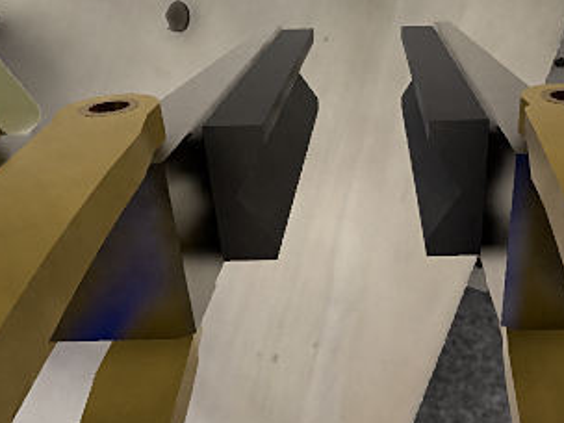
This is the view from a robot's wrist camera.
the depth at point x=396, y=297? 190 mm
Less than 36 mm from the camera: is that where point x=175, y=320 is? No
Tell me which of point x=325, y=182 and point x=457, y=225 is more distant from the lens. Point x=325, y=182
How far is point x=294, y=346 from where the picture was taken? 199 mm
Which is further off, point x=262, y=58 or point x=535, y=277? Point x=262, y=58
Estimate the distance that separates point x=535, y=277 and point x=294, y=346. 149 mm
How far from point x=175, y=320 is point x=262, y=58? 54 mm
